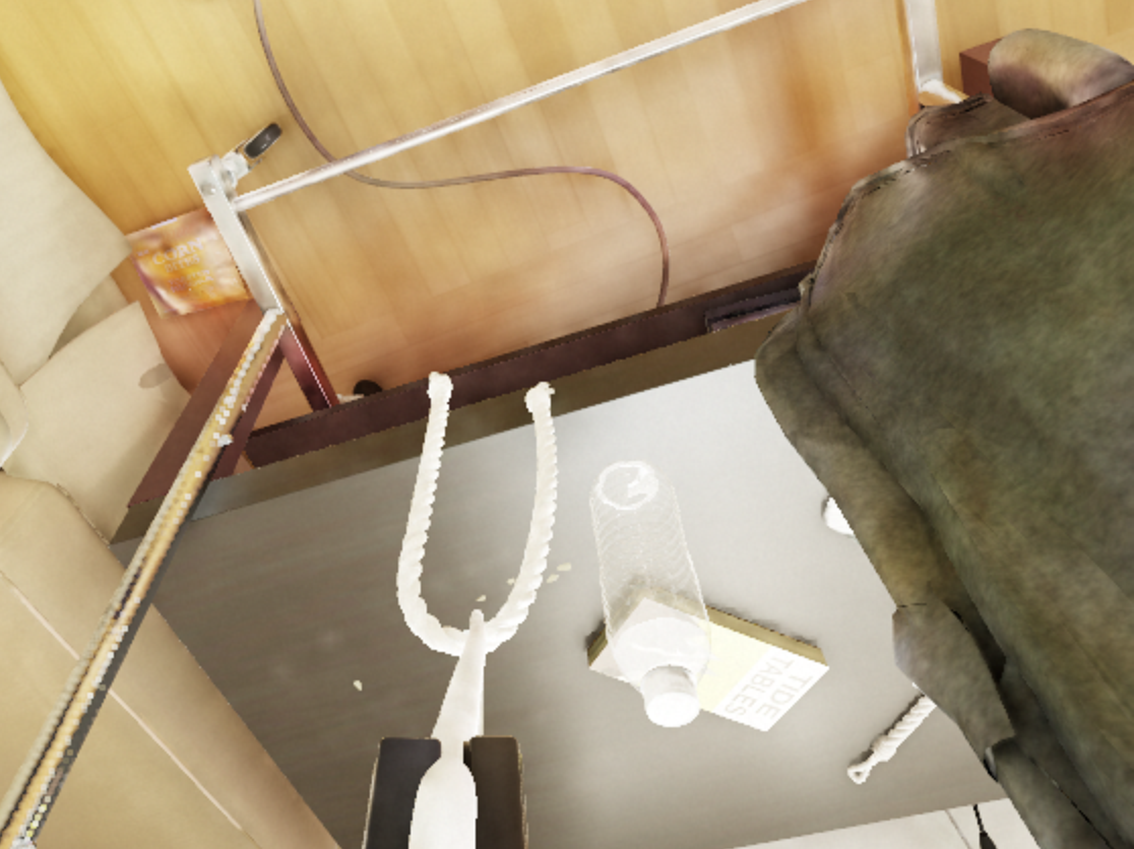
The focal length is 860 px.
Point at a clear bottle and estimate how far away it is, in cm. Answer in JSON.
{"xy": [659, 598], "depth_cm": 50.4}
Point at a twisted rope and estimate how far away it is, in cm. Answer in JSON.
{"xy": [413, 549], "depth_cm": 46.6}
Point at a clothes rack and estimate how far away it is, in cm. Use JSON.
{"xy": [139, 581], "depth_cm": 58.5}
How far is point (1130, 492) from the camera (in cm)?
29.4
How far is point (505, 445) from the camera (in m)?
0.629
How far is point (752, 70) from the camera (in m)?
0.935
